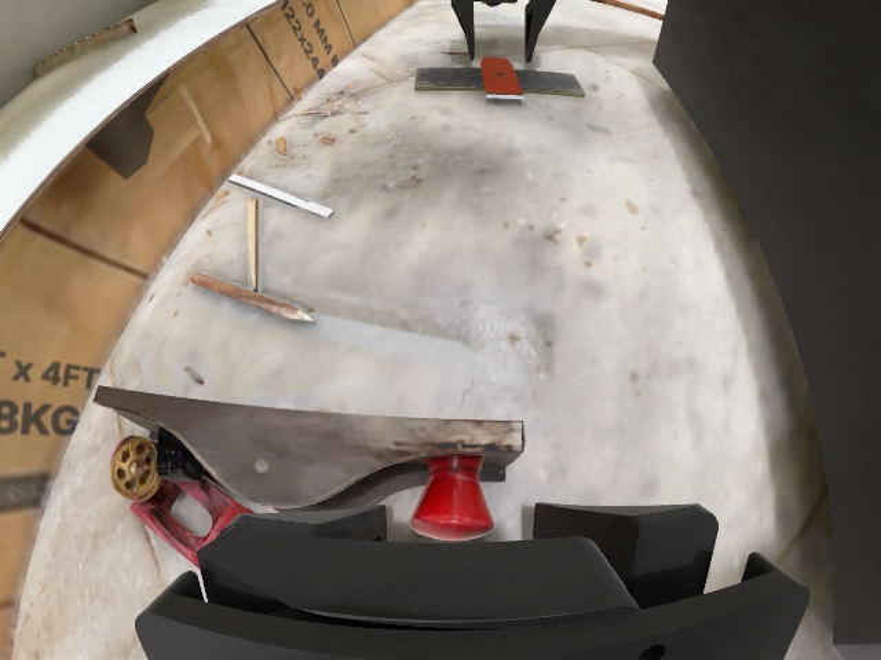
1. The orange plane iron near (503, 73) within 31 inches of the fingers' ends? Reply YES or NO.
YES
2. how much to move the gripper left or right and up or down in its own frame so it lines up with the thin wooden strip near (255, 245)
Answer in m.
left 0.124, up 0.121
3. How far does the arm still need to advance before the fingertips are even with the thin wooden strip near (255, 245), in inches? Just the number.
4.2
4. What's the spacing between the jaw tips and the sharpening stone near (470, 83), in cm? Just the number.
37.3
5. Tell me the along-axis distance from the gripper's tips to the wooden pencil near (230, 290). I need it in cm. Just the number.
8.1
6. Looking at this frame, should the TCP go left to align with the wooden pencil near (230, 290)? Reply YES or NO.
YES
